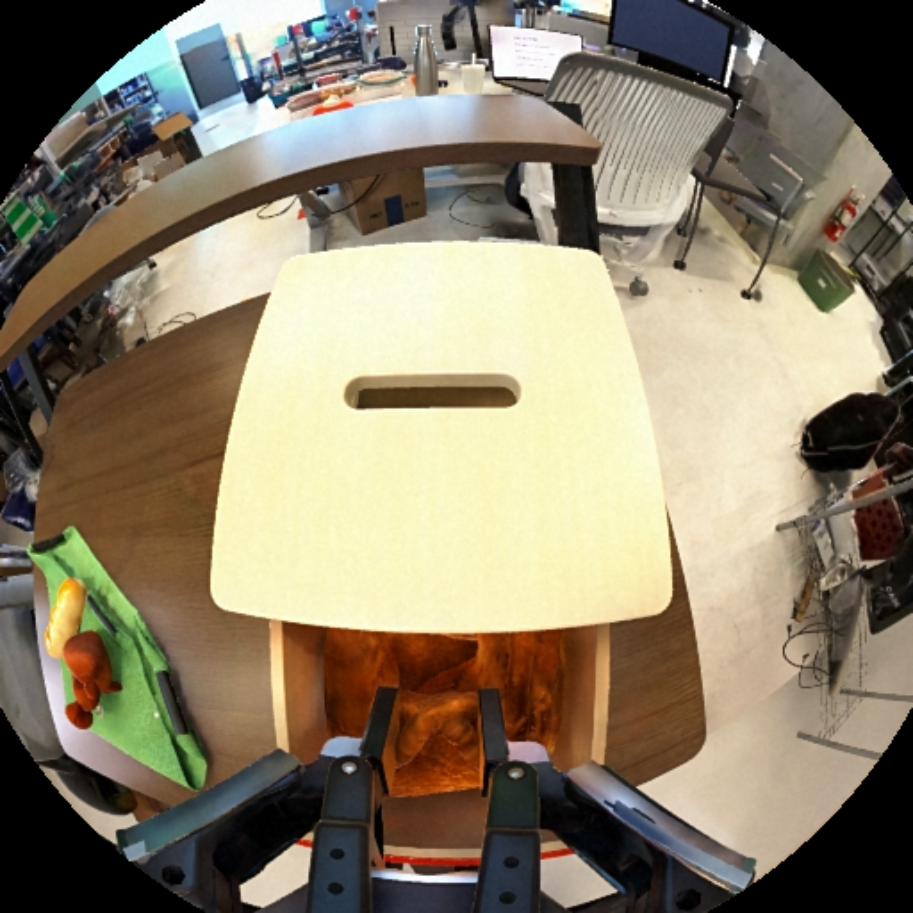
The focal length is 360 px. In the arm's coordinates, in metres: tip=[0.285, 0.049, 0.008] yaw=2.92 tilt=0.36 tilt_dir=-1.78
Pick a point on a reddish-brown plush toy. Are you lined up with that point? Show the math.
Reddish-brown plush toy: at (95, 639)
Going straight down, the gripper lands at: (444, 669)
Gap right in the image ≈ -0.274 m
Gap up in the image ≈ -0.034 m (measured parallel to the ground, though from here the point appears above the landing spot)
Image right, in the arm's axes = (cos(yaw), sin(yaw)) = (cos(2.92), sin(2.92)) = (-0.976, 0.220)
Image up, in the arm's axes = (-sin(yaw), cos(yaw)) = (-0.220, -0.976)
Move = gap right × image right + gap up × image up = -0.274 × (-0.976, 0.220) + (-0.034) × (-0.220, -0.976) = (0.275, -0.027) m
New position = tip + move = (0.285, 0.049) + (0.275, -0.027) = (0.560, 0.022) m
Length of the move = √(0.275² + (-0.027)²) = 0.276 m
Lined up (within 0.02 m)? 0.276 ≥ 0.02, so no
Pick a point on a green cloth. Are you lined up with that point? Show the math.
Green cloth: at (163, 733)
Going straight down, the gripper lands at: (444, 669)
Gap right in the image ≈ -0.212 m
Gap up in the image ≈ -0.097 m
Image right, in the arm's axes = (cos(yaw), sin(yaw)) = (cos(2.92), sin(2.92)) = (-0.976, 0.220)
Image up, in the arm's axes = (-sin(yaw), cos(yaw)) = (-0.220, -0.976)
Move = gap right × image right + gap up × image up = -0.212 × (-0.976, 0.220) + (-0.097) × (-0.220, -0.976) = (0.228, 0.048) m
New position = tip + move = (0.285, 0.049) + (0.228, 0.048) = (0.513, 0.097) m
Length of the move = √(0.228² + 0.048²) = 0.233 m
Lined up (within 0.02 m)? 0.233 ≥ 0.02, so no
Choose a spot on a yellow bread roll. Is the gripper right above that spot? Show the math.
Yellow bread roll: at (74, 594)
Going straight down, the gripper lands at: (444, 669)
Gap right in the image ≈ -0.310 m
Gap up in the image ≈ -0.005 m (measured parallel to the ground, though from here the point appears above the landing spot)
Image right, in the arm's axes = (cos(yaw), sin(yaw)) = (cos(2.92), sin(2.92)) = (-0.976, 0.220)
Image up, in the arm's axes = (-sin(yaw), cos(yaw)) = (-0.220, -0.976)
Move = gap right × image right + gap up × image up = -0.310 × (-0.976, 0.220) + (-0.005) × (-0.220, -0.976) = (0.304, -0.063) m
New position = tip + move = (0.285, 0.049) + (0.304, -0.063) = (0.589, -0.014) m
Length of the move = √(0.304² + (-0.063)²) = 0.310 m
Lined up (within 0.02 m)? 0.310 ≥ 0.02, so no
